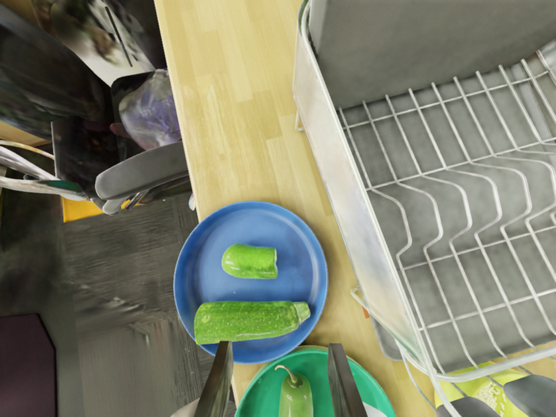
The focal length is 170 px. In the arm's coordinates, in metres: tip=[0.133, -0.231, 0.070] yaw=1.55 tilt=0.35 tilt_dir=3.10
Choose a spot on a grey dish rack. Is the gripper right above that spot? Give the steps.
Grey dish rack: pixel (377, 268)
Spot straight below the gripper: (278, 285)
Offset right in the picture ≈ 0.072 m
Offset up in the picture ≈ 0.044 m
Picture right, in the arm's axes = (cos(yaw), sin(yaw)) = (cos(1.55), sin(1.55)) = (0.021, 1.000)
Picture up, in the arm's axes = (-sin(yaw), cos(yaw)) = (-1.000, 0.021)
Move = offset right × picture right + offset up × picture up = 0.072 × (0.021, 1.000) + 0.044 × (-1.000, 0.021) = (-0.042, 0.073) m
Goal = tip + move = (0.133, -0.231) + (-0.042, 0.073) = (0.091, -0.158) m
Distance to move = √((-0.042)² + 0.073²) = 0.084 m
Lined up (within 0.02 m)? 0.084 ≥ 0.02, so no
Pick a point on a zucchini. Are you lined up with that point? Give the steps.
Zucchini: pixel (259, 326)
Spot straight below the gripper: (278, 285)
Offset right in the picture ≈ -0.020 m
Offset up in the picture ≈ -0.030 m
Picture right, in the arm's axes = (cos(yaw), sin(yaw)) = (cos(1.55), sin(1.55)) = (0.021, 1.000)
Picture up, in the arm's axes = (-sin(yaw), cos(yaw)) = (-1.000, 0.021)
Move = offset right × picture right + offset up × picture up = -0.020 × (0.021, 1.000) + (-0.030) × (-1.000, 0.021) = (0.030, -0.021) m
Goal = tip + move = (0.133, -0.231) + (0.030, -0.021) = (0.163, -0.252) m
Distance to move = √(0.030² + (-0.021)²) = 0.037 m
Lined up (within 0.02 m)? 0.037 ≥ 0.02, so no
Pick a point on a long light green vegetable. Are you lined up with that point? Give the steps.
Long light green vegetable: pixel (291, 405)
Spot straight below the gripper: (278, 285)
Offset right in the picture ≈ 0.013 m
Offset up in the picture ≈ -0.106 m
Picture right, in the arm's axes = (cos(yaw), sin(yaw)) = (cos(1.55), sin(1.55)) = (0.021, 1.000)
Picture up, in the arm's axes = (-sin(yaw), cos(yaw)) = (-1.000, 0.021)
Move = offset right × picture right + offset up × picture up = 0.013 × (0.021, 1.000) + (-0.106) × (-1.000, 0.021) = (0.106, 0.011) m
Goal = tip + move = (0.133, -0.231) + (0.106, 0.011) = (0.239, -0.220) m
Distance to move = √(0.106² + 0.011²) = 0.107 m
Lined up (within 0.02 m)? 0.107 ≥ 0.02, so no
